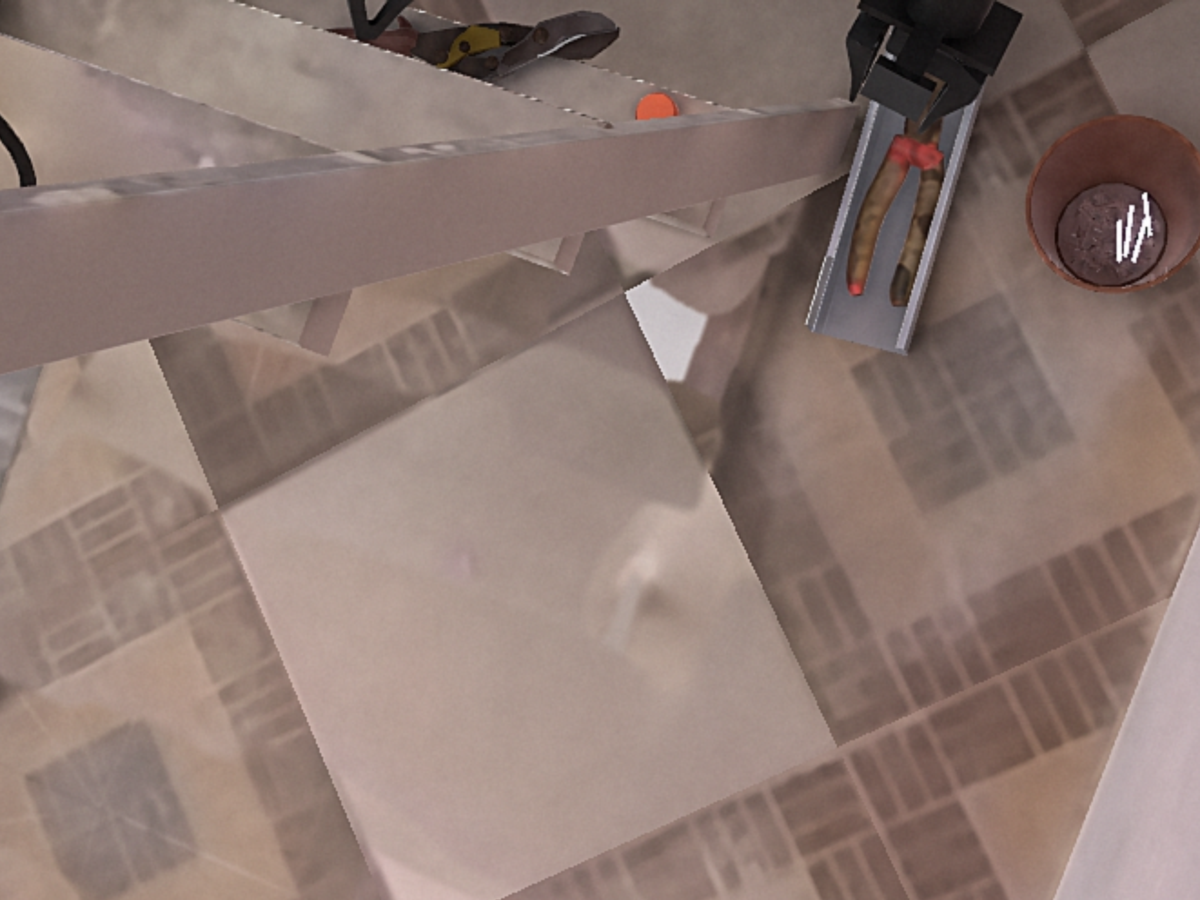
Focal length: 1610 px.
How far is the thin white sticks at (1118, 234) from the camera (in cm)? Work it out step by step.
Real size ≈ 7.6 cm
Edges: (1058, 234), (1163, 234)
Size in the image = 1163 - 1058 = 105 px
Distance = focal length · real size / size in the image = 1610 · 7.6 / 105 = 116.5 cm
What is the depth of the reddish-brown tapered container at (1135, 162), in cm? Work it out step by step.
Real size ≈ 12.6 cm
Edges: (1120, 114), (1120, 293)
Size in the image = 293 - 114 = 179 px
Distance = focal length · real size / size in the image = 1610 · 12.6 / 179 = 113.3 cm
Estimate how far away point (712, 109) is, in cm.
107.6
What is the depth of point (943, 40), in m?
1.08
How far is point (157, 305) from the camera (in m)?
0.55
